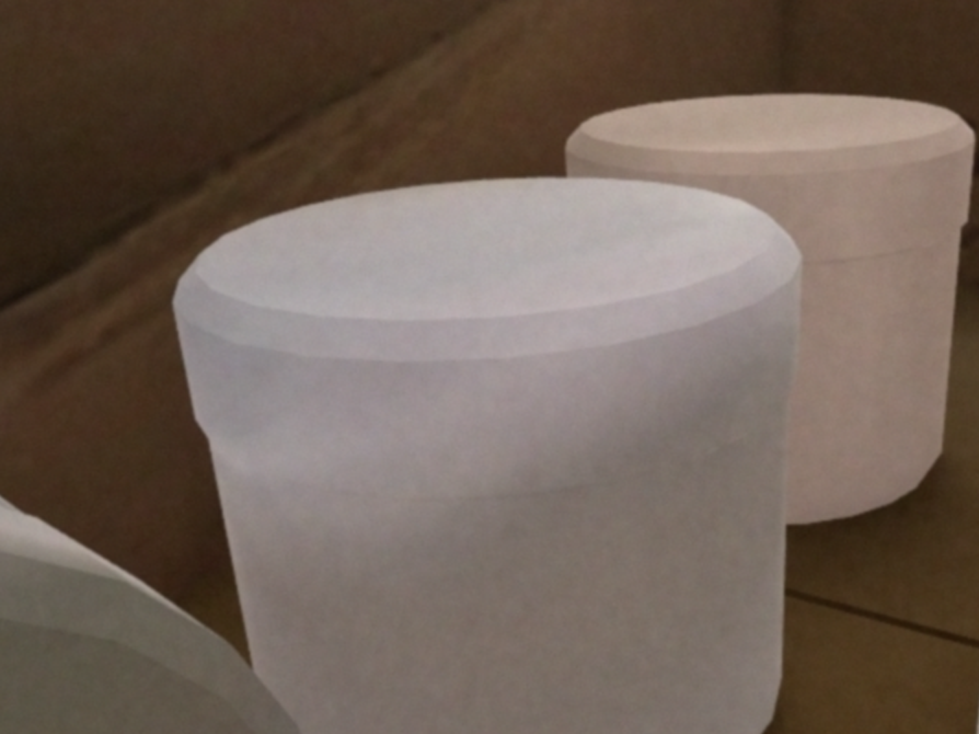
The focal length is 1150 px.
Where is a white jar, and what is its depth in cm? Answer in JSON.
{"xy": [381, 659], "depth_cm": 12.3}
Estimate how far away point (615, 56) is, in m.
0.269
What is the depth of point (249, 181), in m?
0.190
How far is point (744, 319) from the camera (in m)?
0.117
